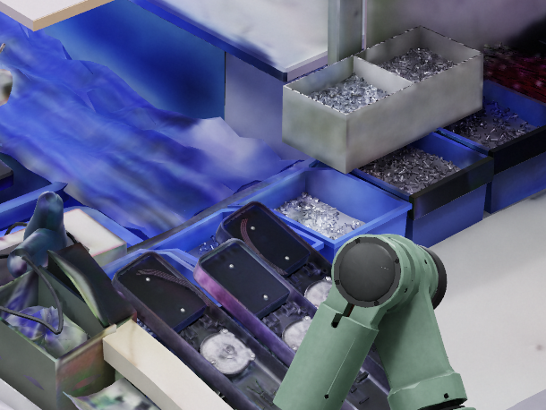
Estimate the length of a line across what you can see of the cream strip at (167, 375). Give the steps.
True size ≈ 4.4 cm
Opposite edges: (149, 397), (181, 360)
Size in pixels = √((181 - 149)² + (397 - 360)²) = 49 px
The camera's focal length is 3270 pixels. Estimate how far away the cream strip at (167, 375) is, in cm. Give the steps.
Depth = focal length · true size / size in pixels = 3270 · 4.4 / 49 = 293.6 cm
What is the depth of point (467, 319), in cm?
309.5
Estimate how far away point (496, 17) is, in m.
3.456
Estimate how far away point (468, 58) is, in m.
3.305
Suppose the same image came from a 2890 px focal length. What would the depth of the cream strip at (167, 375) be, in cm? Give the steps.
Depth = focal length · true size / size in pixels = 2890 · 4.4 / 49 = 259.5 cm
